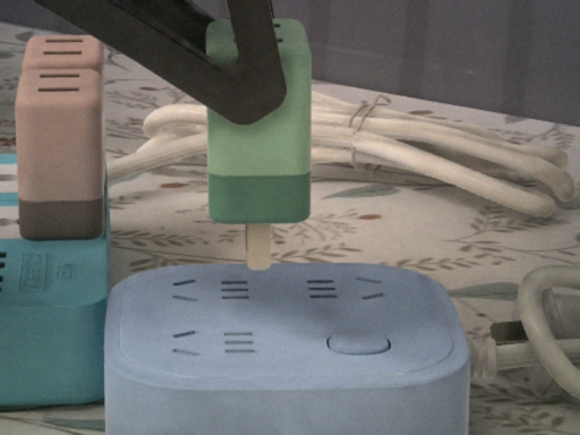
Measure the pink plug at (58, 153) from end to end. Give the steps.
Real size ~ 5.7 cm
Edge pixels: (57, 69), (61, 241)
Apparent size = sqrt((61 - 57)**2 + (241 - 69)**2) = 172 px
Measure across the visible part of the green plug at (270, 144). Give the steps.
Real size ~ 2.6 cm
Edge pixels: (207, 144), (311, 144)
Apparent size = 311 - 207 = 104 px
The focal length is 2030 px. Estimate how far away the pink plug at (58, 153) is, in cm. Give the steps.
Depth = focal length * real size / apparent size = 2030 * 5.7 / 172 = 67.3 cm
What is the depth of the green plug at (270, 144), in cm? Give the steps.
Depth = focal length * real size / apparent size = 2030 * 2.6 / 104 = 50.8 cm
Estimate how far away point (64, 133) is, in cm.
61.1
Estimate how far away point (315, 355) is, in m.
0.533
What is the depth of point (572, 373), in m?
0.564
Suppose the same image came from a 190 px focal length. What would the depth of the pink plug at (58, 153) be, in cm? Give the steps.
Depth = focal length * real size / apparent size = 190 * 5.7 / 172 = 6.3 cm
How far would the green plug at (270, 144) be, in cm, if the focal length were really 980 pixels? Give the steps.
Depth = focal length * real size / apparent size = 980 * 2.6 / 104 = 24.5 cm
